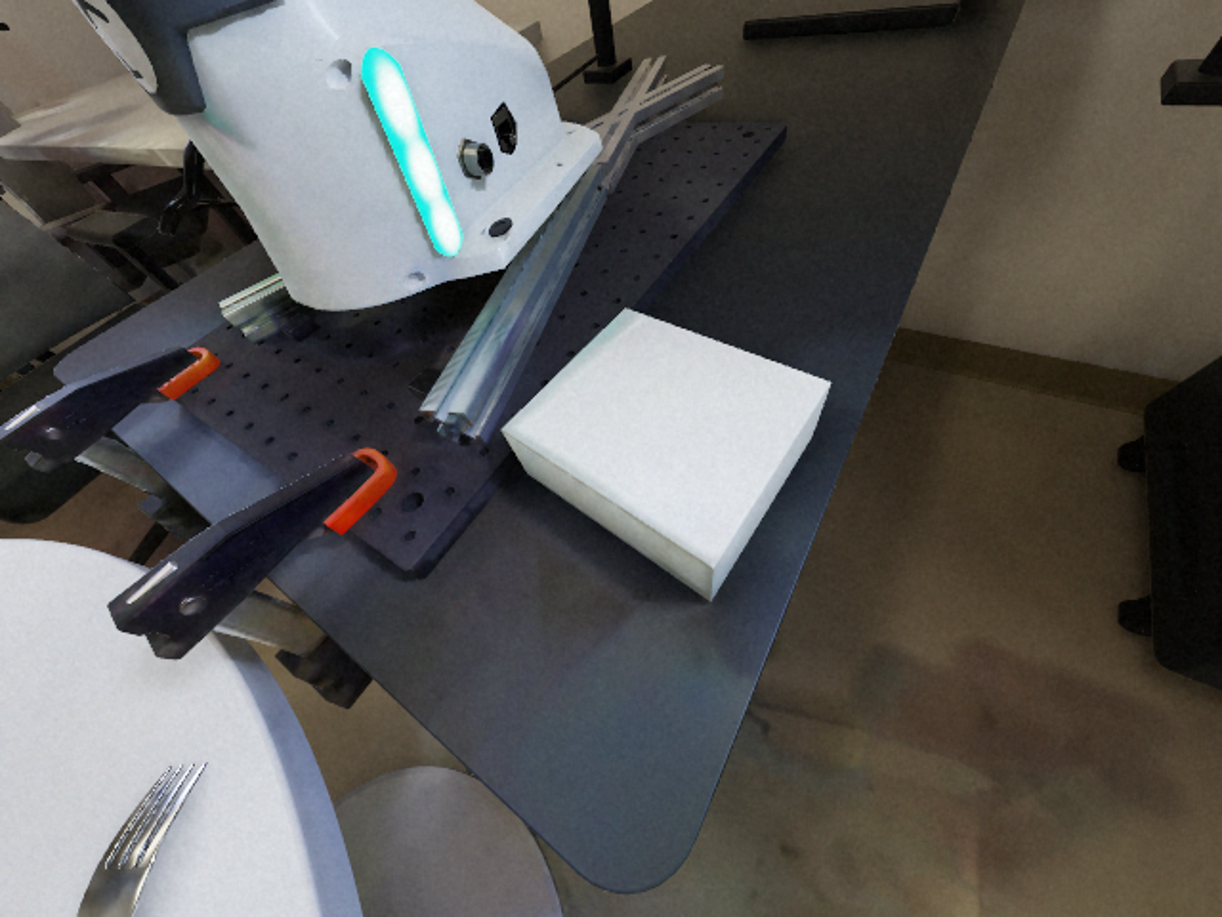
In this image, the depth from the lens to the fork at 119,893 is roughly 16.8 cm.
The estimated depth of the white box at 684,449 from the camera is 15.9 cm.
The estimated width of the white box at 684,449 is 10.6 cm.
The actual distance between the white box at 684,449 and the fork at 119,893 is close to 28.4 cm.
